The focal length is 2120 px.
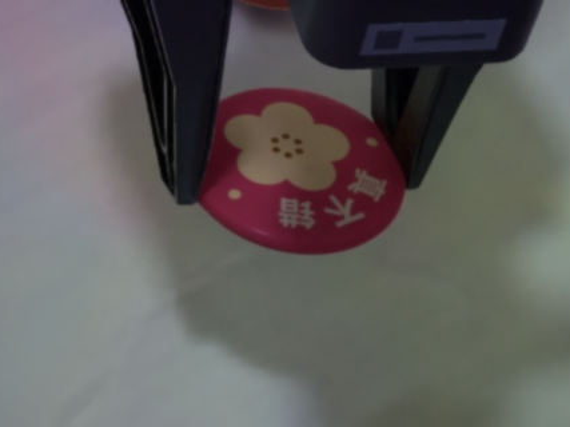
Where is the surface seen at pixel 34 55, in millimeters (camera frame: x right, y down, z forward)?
(-67, -42, 565)

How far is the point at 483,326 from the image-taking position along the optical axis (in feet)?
1.67

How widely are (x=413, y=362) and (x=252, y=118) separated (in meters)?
0.07

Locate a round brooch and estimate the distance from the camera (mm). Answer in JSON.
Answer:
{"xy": [274, 170], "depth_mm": 465}

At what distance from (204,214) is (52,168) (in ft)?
0.14

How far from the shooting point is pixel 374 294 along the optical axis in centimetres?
51.5

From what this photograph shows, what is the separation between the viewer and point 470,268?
519 mm

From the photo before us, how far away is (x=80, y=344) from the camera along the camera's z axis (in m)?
0.51

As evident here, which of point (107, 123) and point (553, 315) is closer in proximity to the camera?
point (553, 315)

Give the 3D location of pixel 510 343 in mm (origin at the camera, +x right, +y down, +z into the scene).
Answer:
(54, 31, 505)

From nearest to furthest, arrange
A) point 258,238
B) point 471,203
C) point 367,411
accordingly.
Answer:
point 258,238, point 367,411, point 471,203

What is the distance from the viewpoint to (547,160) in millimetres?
540

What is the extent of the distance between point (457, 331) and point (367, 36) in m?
0.17

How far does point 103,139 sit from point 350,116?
89 millimetres

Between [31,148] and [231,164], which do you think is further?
[31,148]

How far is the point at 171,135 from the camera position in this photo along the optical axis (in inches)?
17.81

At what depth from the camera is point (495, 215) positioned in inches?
20.83

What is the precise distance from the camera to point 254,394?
1.631ft
